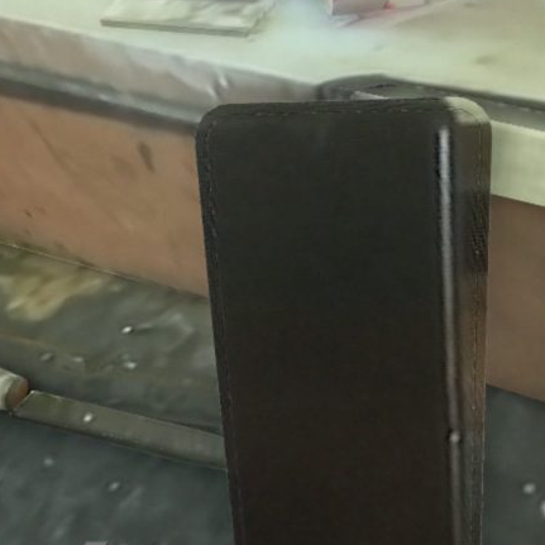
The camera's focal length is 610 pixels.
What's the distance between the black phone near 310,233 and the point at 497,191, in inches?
roughly 2.3 in
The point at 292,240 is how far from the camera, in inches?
roughly 6.6 in
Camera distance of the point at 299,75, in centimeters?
roughly 18.1 cm
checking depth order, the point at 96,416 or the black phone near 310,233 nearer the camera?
the black phone near 310,233
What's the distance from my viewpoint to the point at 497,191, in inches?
roughly 7.0 in
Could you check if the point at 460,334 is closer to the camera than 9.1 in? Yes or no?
yes
